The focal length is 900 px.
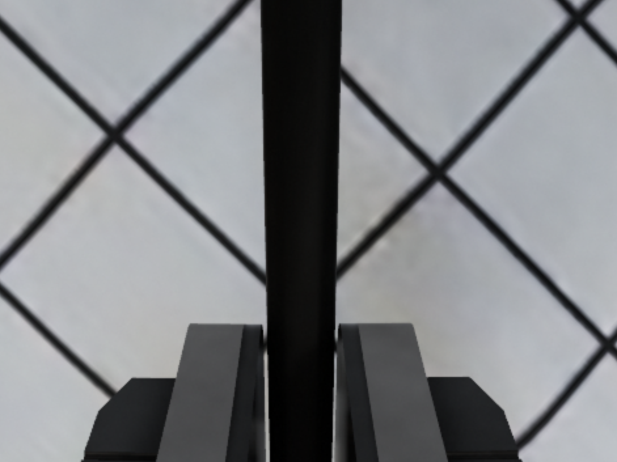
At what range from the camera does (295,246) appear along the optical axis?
0.083 metres

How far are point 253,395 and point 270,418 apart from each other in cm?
1.4

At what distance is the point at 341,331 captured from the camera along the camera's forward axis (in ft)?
0.266

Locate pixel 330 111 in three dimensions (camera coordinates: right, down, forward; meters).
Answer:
(0.002, -0.011, 0.083)

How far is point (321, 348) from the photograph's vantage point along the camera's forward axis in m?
0.084

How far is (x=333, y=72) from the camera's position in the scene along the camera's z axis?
83mm

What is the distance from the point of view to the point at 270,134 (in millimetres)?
83

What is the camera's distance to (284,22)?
8.2 centimetres

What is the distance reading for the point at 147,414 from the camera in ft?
0.250

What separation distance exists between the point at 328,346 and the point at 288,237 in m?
0.011

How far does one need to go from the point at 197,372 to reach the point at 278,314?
1.2 centimetres

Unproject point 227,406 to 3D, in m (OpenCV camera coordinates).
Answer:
(-0.006, 0.014, 0.071)

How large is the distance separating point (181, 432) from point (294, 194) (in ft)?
0.083

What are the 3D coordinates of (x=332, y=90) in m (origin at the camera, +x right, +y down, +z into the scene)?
(0.002, -0.013, 0.083)

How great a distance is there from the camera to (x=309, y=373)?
84 mm

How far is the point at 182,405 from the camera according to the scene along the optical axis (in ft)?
0.232

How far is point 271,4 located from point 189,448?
1.59 inches
